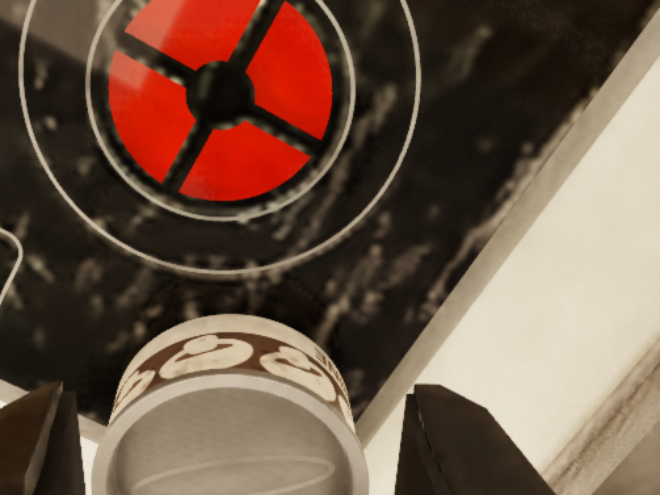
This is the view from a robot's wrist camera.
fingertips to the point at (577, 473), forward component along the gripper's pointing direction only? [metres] I'd say 0.073 metres.
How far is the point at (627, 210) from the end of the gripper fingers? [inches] It measures 4.9 inches.
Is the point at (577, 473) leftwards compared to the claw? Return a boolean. false
